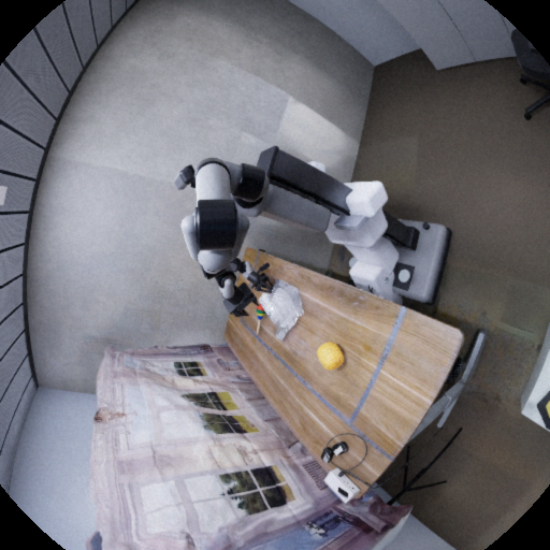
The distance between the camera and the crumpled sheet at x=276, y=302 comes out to 124.0 cm.
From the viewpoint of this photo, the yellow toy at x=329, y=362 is 78.0 cm away.
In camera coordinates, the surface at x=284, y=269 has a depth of 126.1 cm.
